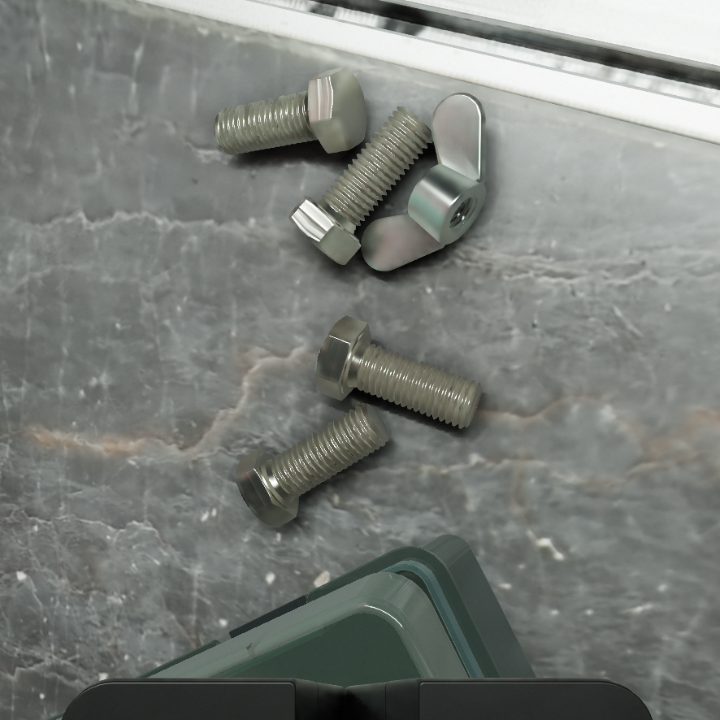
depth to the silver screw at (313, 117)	23.0 cm.
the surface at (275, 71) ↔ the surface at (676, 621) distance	20.9 cm.
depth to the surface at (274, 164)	26.2 cm.
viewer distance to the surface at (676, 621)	21.5 cm.
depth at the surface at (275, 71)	26.2 cm.
